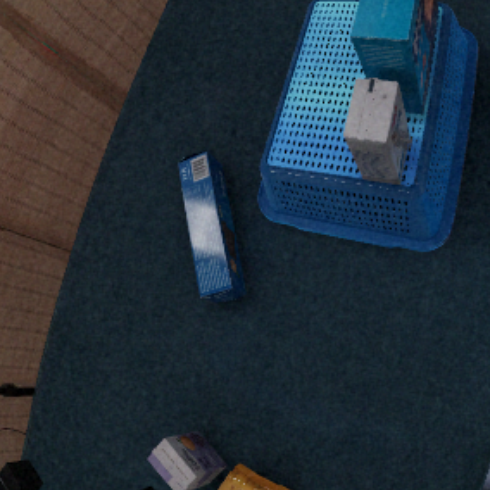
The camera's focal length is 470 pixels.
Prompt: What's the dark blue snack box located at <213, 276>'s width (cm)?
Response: 6.4

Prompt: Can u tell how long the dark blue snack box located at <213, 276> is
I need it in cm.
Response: 21.4

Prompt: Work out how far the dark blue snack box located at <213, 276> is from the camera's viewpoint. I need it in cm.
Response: 60.5

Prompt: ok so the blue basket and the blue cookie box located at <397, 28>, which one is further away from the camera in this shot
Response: blue basket

